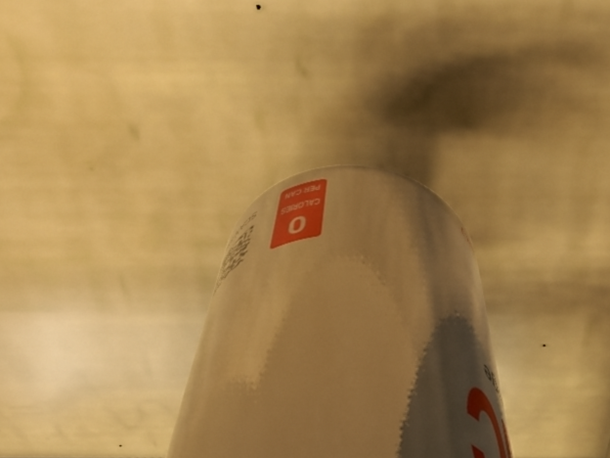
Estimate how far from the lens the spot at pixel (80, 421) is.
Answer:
The depth is 27.9 cm.
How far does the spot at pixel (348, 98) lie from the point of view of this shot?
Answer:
Somewhere near 20.1 cm.
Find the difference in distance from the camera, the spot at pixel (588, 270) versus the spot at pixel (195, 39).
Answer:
Estimated 3.0 cm.
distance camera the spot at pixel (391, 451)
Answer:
The spot at pixel (391, 451) sits about 10.0 cm away.
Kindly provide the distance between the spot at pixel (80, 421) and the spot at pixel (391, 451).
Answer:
It comes to 20.3 cm.
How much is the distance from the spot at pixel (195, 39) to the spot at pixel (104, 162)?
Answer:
Best guess: 4.6 cm.
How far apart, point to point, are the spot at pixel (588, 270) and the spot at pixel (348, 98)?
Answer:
I get 9.0 cm.
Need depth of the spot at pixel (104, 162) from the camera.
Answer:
I'd estimate 21.8 cm.
